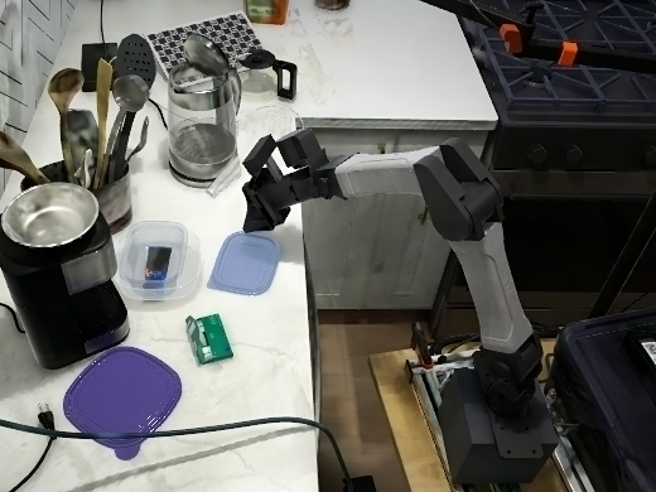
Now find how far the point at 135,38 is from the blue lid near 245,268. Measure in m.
0.48 m
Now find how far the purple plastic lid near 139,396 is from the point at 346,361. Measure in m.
1.25 m
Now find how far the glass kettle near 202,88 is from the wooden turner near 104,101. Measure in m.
0.26 m
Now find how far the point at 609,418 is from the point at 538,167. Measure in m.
0.81 m
